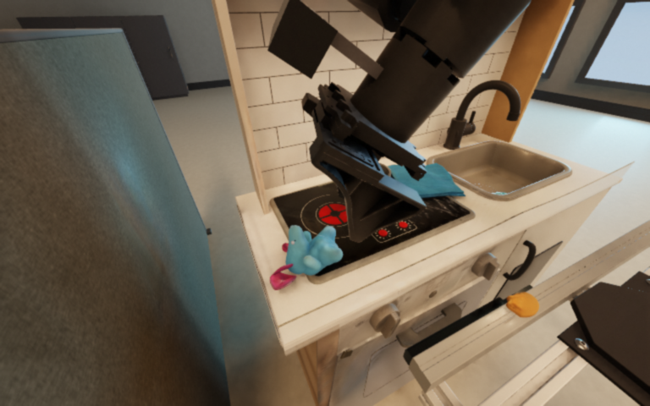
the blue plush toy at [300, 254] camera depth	281 mm
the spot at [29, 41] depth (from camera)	258 mm
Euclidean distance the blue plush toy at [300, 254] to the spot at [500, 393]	201 mm
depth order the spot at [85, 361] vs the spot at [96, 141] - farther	the spot at [96, 141]
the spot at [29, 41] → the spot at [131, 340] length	340 mm
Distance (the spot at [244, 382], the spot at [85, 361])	579 mm
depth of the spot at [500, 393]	173 mm
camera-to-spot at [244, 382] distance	661 mm
